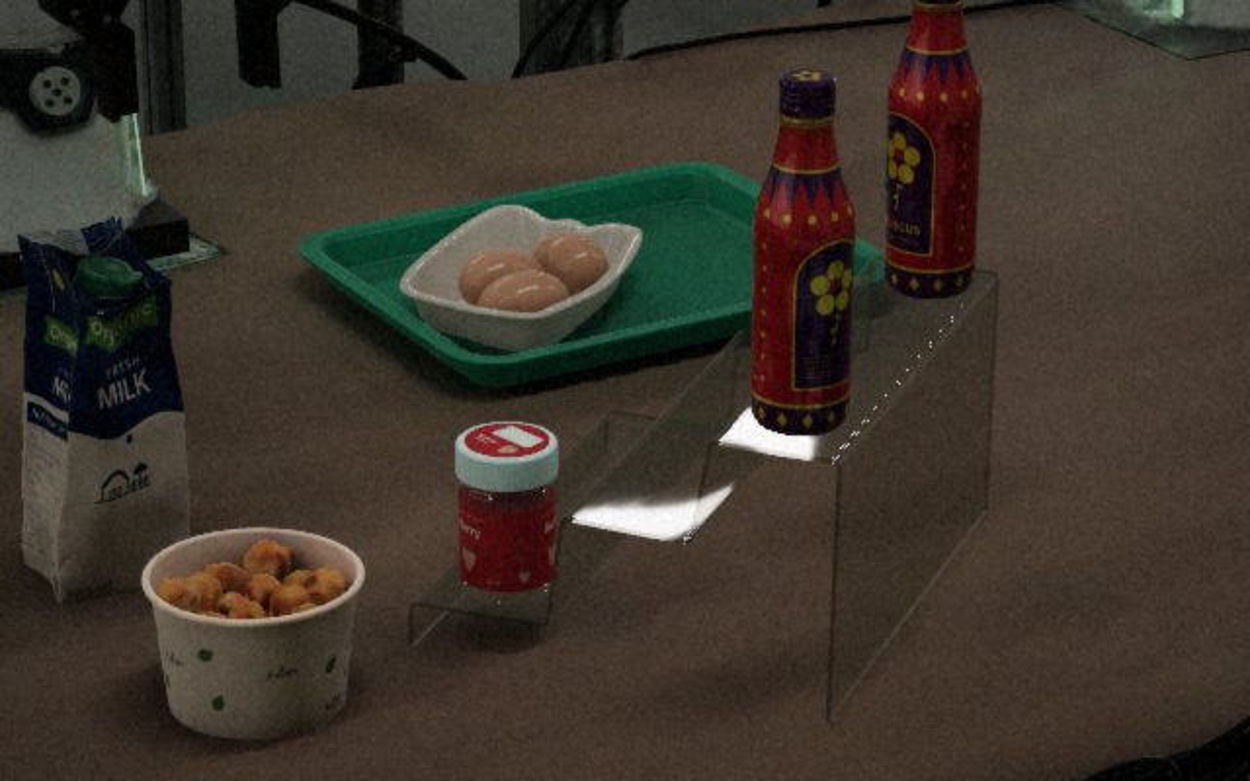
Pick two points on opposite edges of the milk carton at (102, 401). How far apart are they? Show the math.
Actual size ~ 20.6 cm
Opposite edges: (99, 222), (106, 595)
Size in the image = sqrt((106 - 99)**2 + (595 - 222)**2) = 373 px
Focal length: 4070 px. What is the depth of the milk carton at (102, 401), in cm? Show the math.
Distance = focal length * actual size / size in the image = 4070 * 20.6 / 373 = 224.8 cm
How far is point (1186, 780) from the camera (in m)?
2.054
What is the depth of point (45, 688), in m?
2.146
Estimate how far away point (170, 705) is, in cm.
211.7
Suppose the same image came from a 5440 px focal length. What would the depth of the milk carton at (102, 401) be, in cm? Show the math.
Distance = focal length * actual size / size in the image = 5440 * 20.6 / 373 = 300.4 cm
